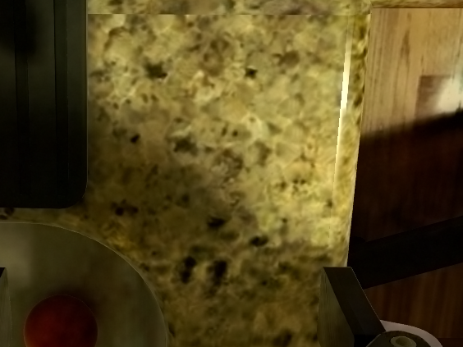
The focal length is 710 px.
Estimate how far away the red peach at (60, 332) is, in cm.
61.4
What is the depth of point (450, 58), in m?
1.273
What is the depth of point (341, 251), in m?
0.394
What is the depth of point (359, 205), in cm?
136.3
